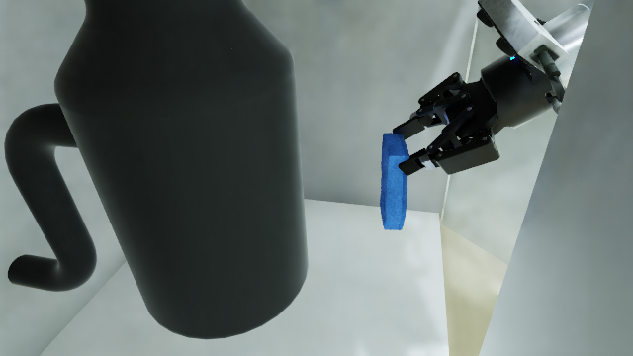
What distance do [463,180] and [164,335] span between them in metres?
0.582

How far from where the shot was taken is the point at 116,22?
21.6cm

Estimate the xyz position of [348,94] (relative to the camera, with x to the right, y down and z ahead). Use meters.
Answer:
(0.060, -0.156, 0.691)

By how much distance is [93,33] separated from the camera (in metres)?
0.222

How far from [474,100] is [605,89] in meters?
0.234

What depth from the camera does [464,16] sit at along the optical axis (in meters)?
0.581

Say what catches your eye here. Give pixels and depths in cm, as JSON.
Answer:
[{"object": "blue sponge", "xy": [398, 211], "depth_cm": 46.2}]

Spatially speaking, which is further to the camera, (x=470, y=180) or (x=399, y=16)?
(x=470, y=180)

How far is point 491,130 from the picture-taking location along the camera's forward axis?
0.384 meters

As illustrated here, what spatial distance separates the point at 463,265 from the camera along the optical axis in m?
0.818

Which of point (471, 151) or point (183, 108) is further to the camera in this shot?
point (471, 151)

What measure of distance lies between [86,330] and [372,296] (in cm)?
45.0

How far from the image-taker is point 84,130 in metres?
0.228

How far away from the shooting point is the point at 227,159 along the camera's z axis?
239mm

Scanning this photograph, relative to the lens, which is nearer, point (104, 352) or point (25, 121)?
point (25, 121)

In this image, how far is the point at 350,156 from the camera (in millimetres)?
760

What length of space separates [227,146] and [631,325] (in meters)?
0.217

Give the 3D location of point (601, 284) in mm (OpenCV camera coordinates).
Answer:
(133, 50, 172)
